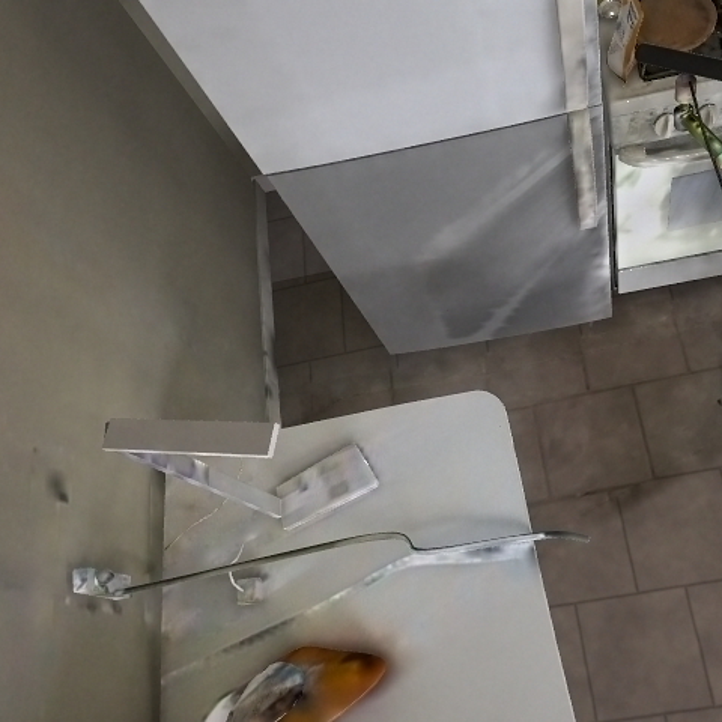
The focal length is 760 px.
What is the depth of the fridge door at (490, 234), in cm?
190.8
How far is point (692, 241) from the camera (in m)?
2.144
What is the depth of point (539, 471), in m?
2.291
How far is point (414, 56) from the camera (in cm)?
133.0
